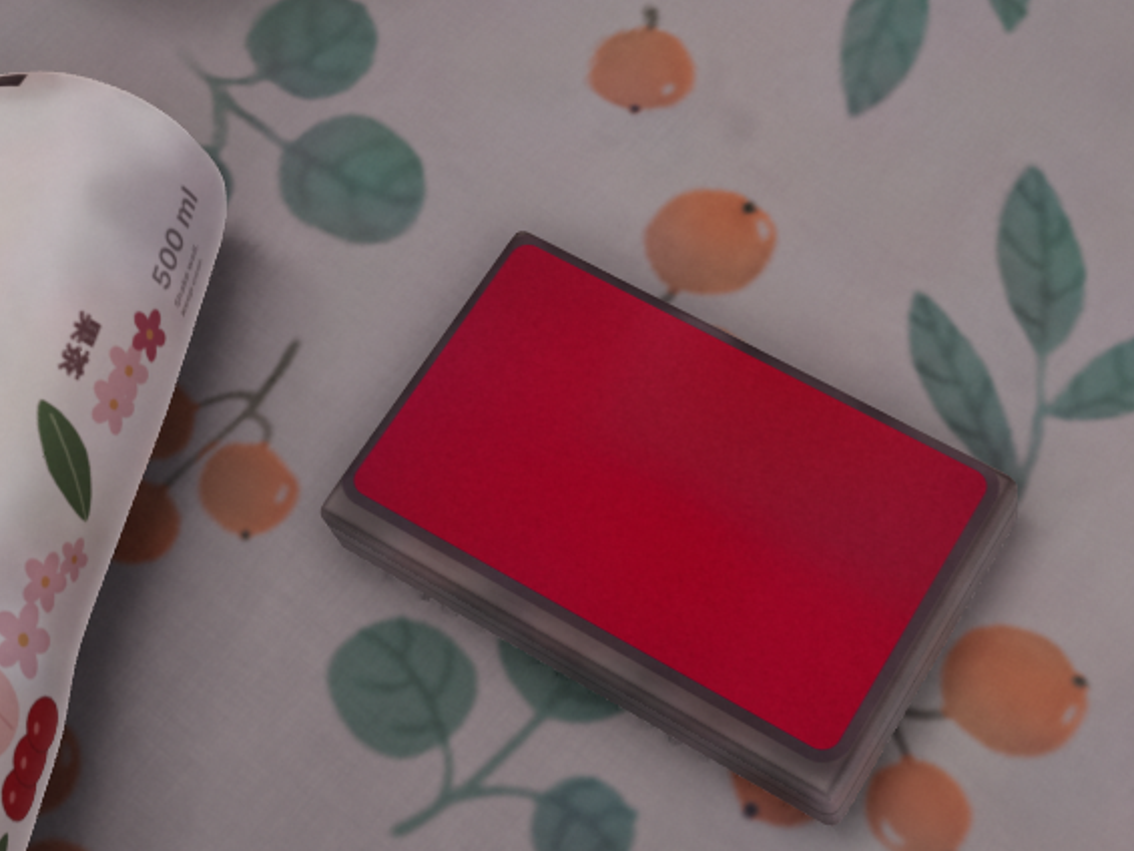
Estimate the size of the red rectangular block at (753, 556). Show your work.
Actual size ≈ 12.5 cm
Endpoints: (421, 365), (935, 660)
Size in the image = sqrt((935 - 421)^2 + (660 - 365)^2) = 593 px
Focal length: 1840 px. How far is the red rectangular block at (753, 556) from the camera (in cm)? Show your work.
Depth = focal length * actual size / size in the image = 1840 * 12.5 / 593 = 38.8 cm
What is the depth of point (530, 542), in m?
0.381
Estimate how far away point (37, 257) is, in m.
0.359
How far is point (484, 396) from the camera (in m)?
0.393
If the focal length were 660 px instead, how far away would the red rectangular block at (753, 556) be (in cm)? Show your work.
Depth = focal length * actual size / size in the image = 660 * 12.5 / 593 = 13.9 cm
